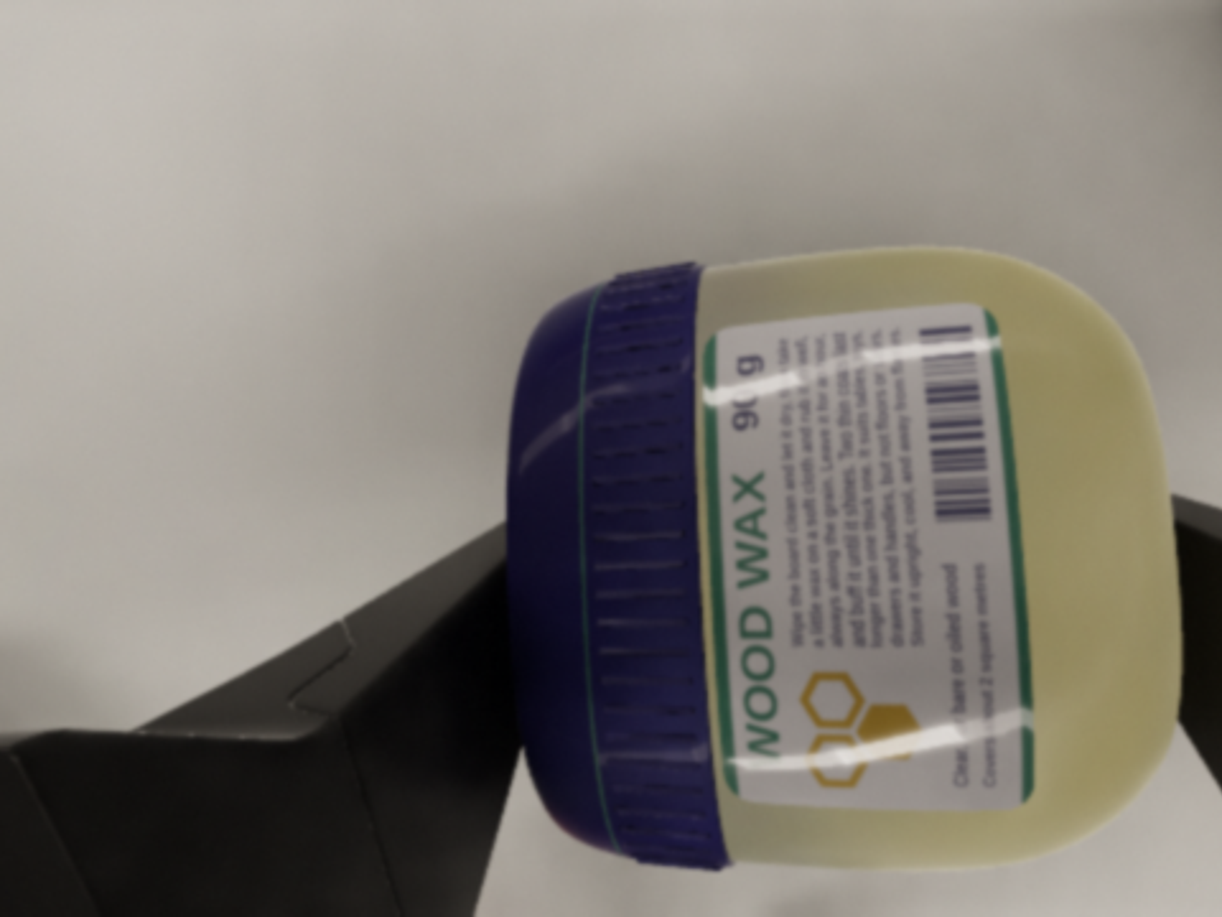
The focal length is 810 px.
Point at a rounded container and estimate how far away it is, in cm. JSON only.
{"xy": [737, 648], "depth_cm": 8.0}
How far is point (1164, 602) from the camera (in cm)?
7.5
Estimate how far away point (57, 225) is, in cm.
14.7
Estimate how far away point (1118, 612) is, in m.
0.07
